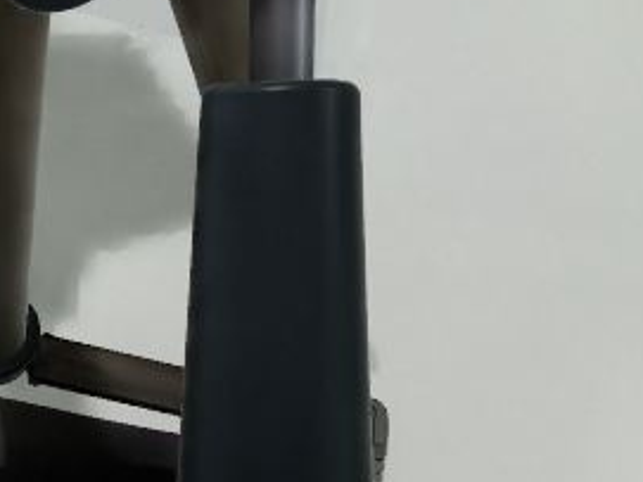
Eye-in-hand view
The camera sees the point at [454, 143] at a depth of 52.1 cm.
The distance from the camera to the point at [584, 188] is 53.6 cm.
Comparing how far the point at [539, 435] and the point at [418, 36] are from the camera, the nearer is the point at [539, 435].
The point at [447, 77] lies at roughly 53.8 cm from the camera.
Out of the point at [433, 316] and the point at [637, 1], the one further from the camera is the point at [637, 1].
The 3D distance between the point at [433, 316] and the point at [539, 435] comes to 7.2 cm.
